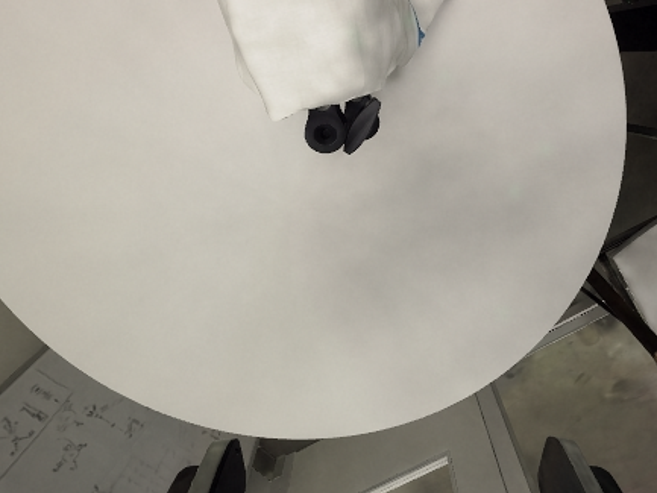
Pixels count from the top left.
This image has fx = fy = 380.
Relative to the gripper, is pixel (254,207) on the left? Reply YES or NO.
YES.
Relative to the gripper, is pixel (440,143) on the left? Reply YES or NO.
NO.
How far forward along the tool axis does pixel (440,143) sit relative to the gripper's fingertips?
0.395 m.
how far is pixel (440,143) off the gripper line vertically in the hand cam
Up: 0.004 m.
How far in front of the tool tip does pixel (254,207) sit along the gripper's pointing direction, ignoring sideways offset?
0.389 m.
